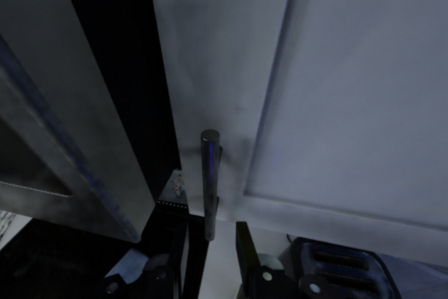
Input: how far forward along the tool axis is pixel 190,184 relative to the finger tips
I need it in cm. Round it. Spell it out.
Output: seven centimetres
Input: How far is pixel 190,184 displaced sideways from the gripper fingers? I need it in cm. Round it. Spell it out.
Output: two centimetres left
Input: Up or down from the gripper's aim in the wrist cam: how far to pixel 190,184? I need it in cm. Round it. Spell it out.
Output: one centimetre up
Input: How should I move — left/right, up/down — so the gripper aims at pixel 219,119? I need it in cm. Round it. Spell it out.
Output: one centimetre right and eight centimetres up
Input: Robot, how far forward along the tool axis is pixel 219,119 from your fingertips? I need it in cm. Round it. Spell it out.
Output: two centimetres
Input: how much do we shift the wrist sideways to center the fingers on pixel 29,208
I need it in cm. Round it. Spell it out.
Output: fifteen centimetres left
